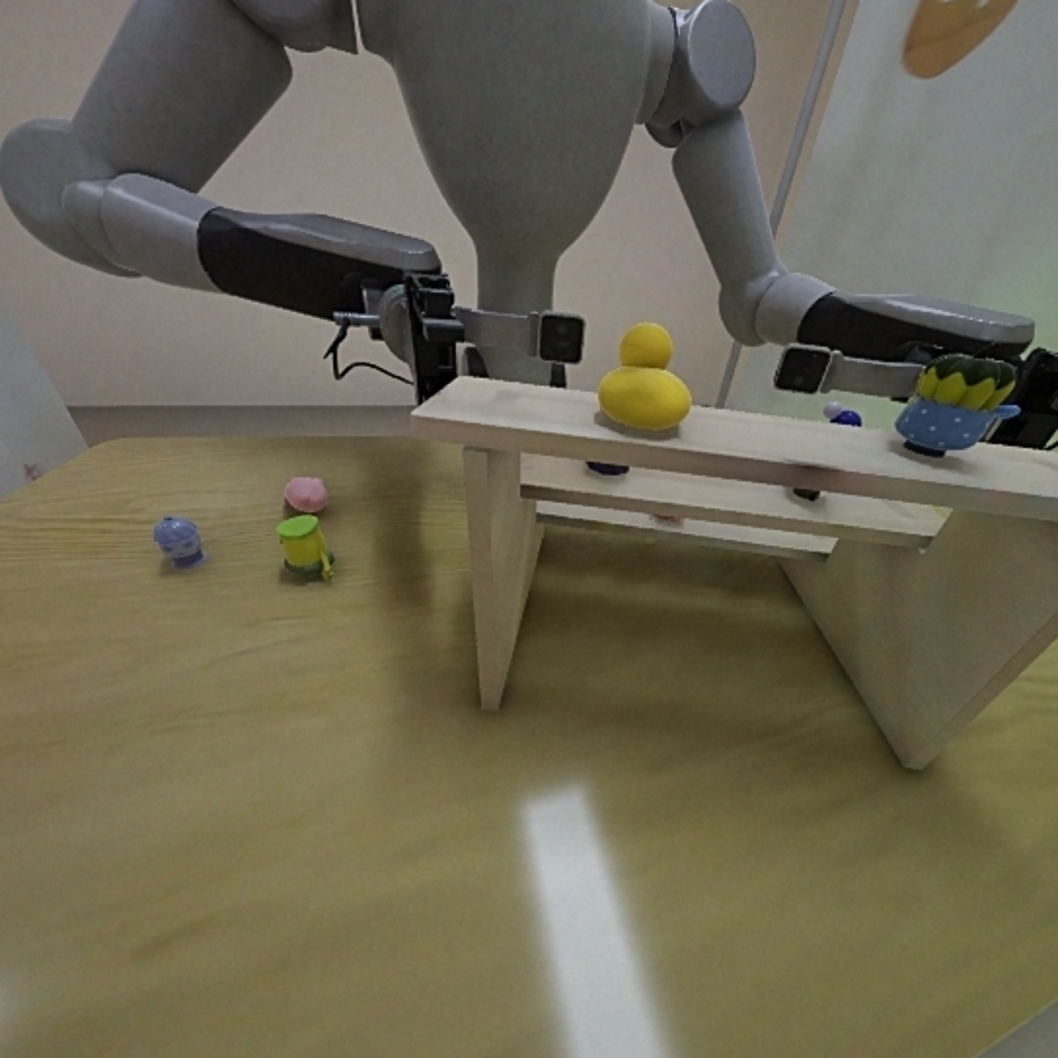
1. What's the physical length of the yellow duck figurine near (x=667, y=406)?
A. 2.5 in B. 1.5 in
B
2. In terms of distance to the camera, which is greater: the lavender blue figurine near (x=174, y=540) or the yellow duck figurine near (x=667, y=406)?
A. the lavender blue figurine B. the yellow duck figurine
A
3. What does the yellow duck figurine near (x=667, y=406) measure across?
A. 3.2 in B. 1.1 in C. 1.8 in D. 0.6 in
B
